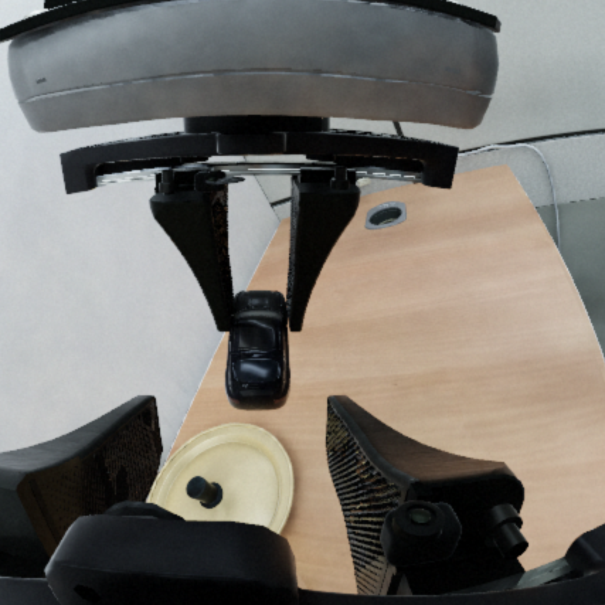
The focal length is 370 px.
Operator: what is distance of point (4, 298) to the camera
[inches]
Robot: 9.6 in or so.
Operator: What's the camera depth reading for the black toy car at pixel (250, 353) in inches?
Robot: 5.8 in, roughly.
Operator: the camera and point (398, 203) more than 10 in apart?
Robot: Yes.
Operator: What depth does the camera see point (293, 340) at in inches?
Robot: It's 17.2 in away.
Operator: Which of the two, point (437, 251) or point (125, 191), is further from the camera?
Robot: Farther: point (437, 251)
Operator: camera to point (345, 342) distance pls
[inches]
Robot: Close to 15.7 in.
Operator: So is point (214, 459) further from the camera than 9 in, would you say?
Robot: Yes.
Operator: So how far is point (214, 459) from the black toy car at pixel (250, 353) in inches?
Robot: My estimate is 9.6 in.
